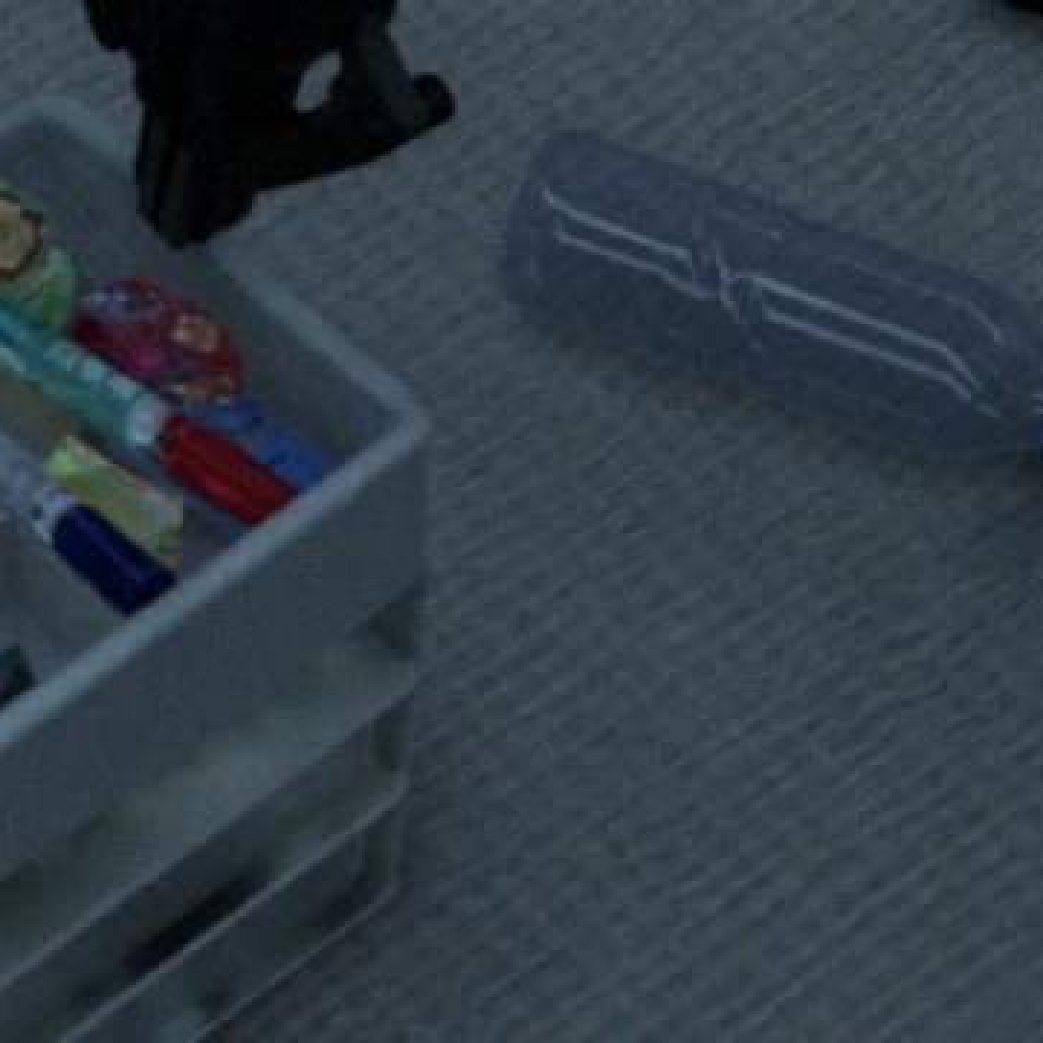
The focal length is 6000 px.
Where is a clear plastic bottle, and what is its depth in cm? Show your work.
Position in the image: (714, 239)
Opposite edges: (762, 394), (826, 220)
Size in the image = sqrt((826 - 762)^2 + (394 - 220)^2) = 185 px
Physical size: about 5.2 cm
Depth = focal length * physical size / size in the image = 6000 * 5.2 / 185 = 168.6 cm
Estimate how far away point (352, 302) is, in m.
1.72
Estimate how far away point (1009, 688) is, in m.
1.66
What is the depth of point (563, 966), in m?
1.62
